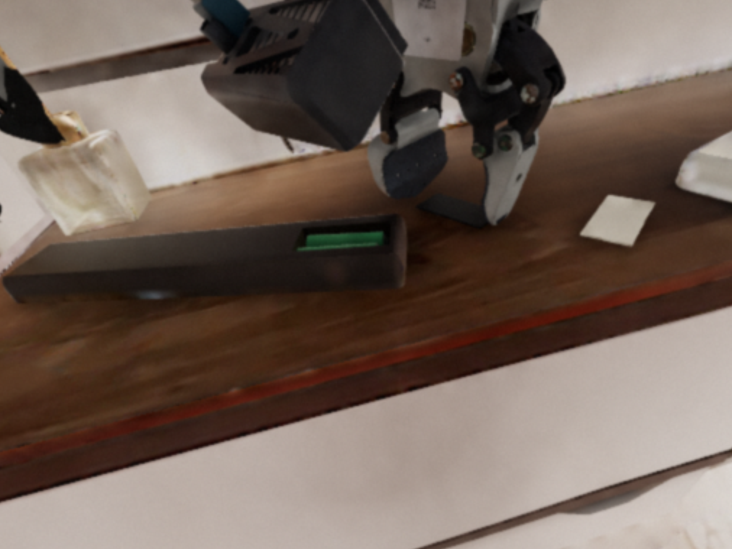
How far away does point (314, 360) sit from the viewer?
6.10 inches

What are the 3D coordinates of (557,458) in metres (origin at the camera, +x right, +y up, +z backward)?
(0.105, -0.102, -0.205)

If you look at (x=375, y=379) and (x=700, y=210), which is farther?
(x=700, y=210)

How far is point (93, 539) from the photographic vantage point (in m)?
0.151

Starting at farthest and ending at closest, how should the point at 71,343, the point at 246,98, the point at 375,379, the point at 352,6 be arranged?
the point at 71,343 > the point at 375,379 > the point at 246,98 > the point at 352,6

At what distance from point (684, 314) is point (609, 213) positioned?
0.075 metres

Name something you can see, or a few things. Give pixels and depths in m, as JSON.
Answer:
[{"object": "glass reed diffuser bottle", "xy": [88, 175], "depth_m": 0.269}, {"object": "black remote control", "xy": [52, 273], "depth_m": 0.209}, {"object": "black remote battery cover", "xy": [473, 214], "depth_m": 0.228}]

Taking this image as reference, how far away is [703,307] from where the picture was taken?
156 mm

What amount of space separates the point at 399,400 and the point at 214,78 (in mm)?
131

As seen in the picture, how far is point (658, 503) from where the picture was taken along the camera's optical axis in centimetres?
30.3

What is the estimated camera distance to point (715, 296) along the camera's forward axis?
15.9 centimetres

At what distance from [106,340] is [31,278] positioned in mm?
75

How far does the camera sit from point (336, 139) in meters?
0.104

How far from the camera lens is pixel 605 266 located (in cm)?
17.7

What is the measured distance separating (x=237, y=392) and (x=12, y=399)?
0.345ft

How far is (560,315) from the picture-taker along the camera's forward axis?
164 millimetres

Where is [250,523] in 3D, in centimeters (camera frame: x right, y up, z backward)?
(-5.4, -11.6, -17.2)

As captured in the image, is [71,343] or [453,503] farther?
[453,503]
